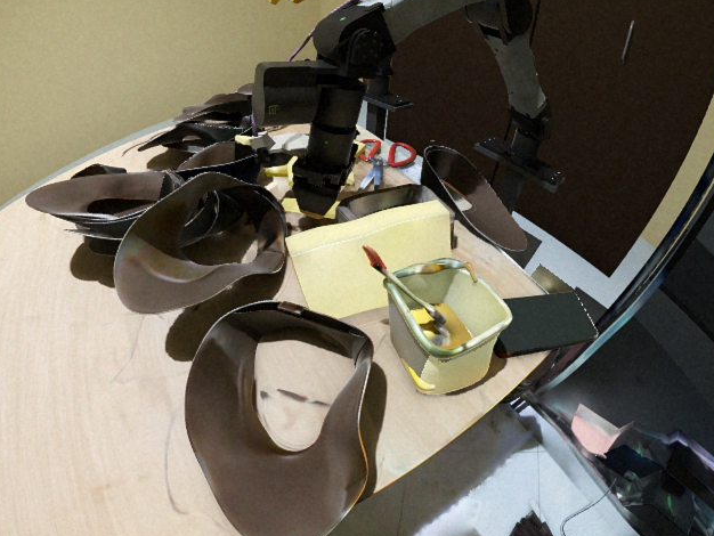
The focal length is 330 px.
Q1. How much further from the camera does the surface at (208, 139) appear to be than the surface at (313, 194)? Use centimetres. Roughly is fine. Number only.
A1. 12

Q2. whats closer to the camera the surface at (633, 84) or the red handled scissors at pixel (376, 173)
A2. red handled scissors at pixel (376, 173)

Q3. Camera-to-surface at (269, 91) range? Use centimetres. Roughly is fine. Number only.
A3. 28

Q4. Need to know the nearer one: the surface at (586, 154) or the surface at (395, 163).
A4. surface at (395, 163)

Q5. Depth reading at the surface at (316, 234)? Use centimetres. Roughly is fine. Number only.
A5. 32

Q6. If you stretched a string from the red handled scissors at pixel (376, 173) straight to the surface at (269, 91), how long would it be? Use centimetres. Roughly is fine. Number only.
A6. 28

